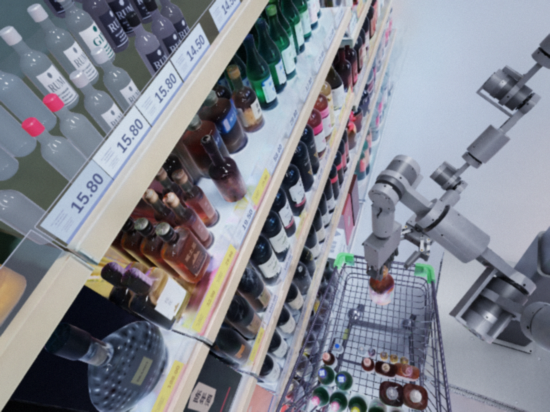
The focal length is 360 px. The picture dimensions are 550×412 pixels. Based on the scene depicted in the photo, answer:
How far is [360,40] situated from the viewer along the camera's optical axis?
1.607 m

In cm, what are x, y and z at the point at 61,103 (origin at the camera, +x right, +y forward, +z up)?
(-23.7, 39.7, 11.5)

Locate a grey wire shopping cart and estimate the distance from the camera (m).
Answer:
[347,258], 1.391 m

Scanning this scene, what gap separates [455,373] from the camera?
4.382ft

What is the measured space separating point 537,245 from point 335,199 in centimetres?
88.4

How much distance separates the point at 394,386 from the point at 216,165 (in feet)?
3.272

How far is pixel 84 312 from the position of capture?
0.572 m

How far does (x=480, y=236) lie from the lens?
2.185ft

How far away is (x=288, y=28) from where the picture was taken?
1039 millimetres

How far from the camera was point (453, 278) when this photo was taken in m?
1.534

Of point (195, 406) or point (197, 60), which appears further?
point (195, 406)

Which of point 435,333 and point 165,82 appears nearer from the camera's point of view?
point 165,82

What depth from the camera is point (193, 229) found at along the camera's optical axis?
0.748 metres

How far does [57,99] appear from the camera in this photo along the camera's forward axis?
392 millimetres

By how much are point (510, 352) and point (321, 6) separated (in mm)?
1476

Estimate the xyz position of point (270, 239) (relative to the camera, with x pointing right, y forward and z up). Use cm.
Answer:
(-1.4, 105.1, -9.8)

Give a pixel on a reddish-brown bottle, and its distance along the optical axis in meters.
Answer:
(377, 293), 1.023 meters

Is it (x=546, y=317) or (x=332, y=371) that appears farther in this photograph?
(x=332, y=371)

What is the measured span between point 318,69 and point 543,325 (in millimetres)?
859
